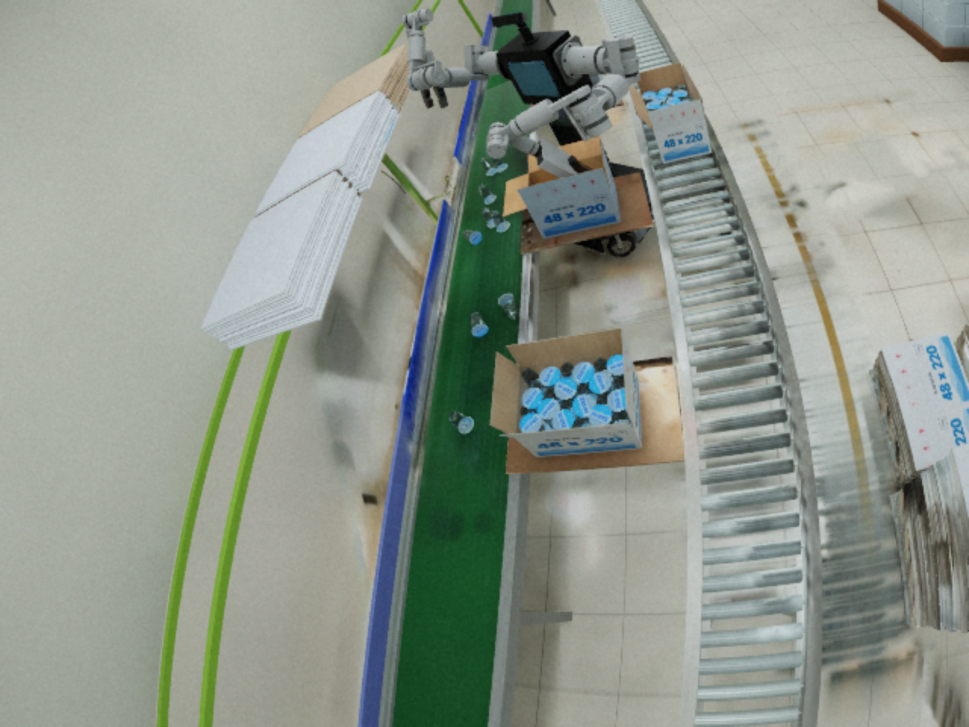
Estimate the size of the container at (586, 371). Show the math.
True span ~ 40.2 cm
Edge pixels: (492, 400), (638, 387)
Span in the image = sqrt((638 - 492)**2 + (400 - 387)**2) = 147 px
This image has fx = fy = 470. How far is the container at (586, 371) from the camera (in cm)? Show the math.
Depth = focal length * true span / span in the image = 470 * 40.2 / 147 = 128.5 cm
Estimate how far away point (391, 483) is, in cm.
147.8
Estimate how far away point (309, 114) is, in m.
2.083
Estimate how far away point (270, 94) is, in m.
1.839
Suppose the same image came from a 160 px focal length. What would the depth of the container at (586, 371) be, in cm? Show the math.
Depth = focal length * true span / span in the image = 160 * 40.2 / 147 = 43.8 cm
